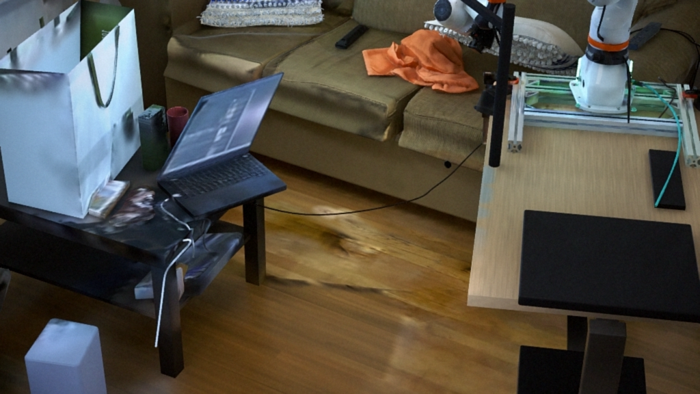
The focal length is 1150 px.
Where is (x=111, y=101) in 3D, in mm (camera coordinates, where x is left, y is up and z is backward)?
(697, 279, -3375)

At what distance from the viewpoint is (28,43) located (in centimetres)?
329.6

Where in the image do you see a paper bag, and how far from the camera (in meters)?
[78, 61], 3.610 meters

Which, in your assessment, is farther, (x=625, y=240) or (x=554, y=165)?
(x=554, y=165)

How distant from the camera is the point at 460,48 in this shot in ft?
13.74

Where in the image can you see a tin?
(156,126)

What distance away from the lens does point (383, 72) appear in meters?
4.08

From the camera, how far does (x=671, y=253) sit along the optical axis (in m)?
2.67

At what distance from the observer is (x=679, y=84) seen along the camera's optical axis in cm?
336.6

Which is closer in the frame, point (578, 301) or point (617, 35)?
point (578, 301)

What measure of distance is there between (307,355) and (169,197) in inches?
24.82

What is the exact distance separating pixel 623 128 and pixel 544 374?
2.338 ft

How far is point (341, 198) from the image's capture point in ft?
13.84

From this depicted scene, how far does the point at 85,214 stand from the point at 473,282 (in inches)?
49.19

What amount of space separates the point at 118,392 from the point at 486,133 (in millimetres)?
1327

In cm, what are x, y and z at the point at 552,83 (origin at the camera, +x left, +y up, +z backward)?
(-59.4, 33.3, -339.1)

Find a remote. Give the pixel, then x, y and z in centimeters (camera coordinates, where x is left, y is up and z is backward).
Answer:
[650,29], at (-97.2, 54.1, -373.4)

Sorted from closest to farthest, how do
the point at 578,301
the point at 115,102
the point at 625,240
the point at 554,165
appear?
the point at 578,301, the point at 625,240, the point at 554,165, the point at 115,102

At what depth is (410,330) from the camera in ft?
11.76

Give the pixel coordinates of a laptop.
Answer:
(240,178)

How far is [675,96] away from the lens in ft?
10.83

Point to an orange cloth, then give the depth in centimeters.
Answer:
[441,70], 401.6 centimeters
